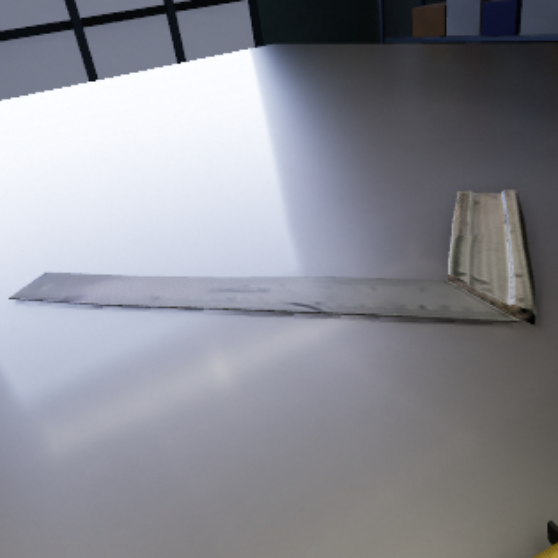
the spot at pixel x=204, y=463 depth (from camera): 19.5 cm
the spot at pixel x=232, y=353 depth value: 25.4 cm
nearer of the spot at pixel x=454, y=495 and the spot at pixel x=534, y=204: The spot at pixel x=454, y=495
d(the spot at pixel x=183, y=257, the spot at pixel x=232, y=353): 12.6 cm
farther of the spot at pixel x=121, y=415 and the spot at pixel x=452, y=523: The spot at pixel x=121, y=415
the spot at pixel x=454, y=495 to the spot at pixel x=534, y=204 straight line: 24.8 cm
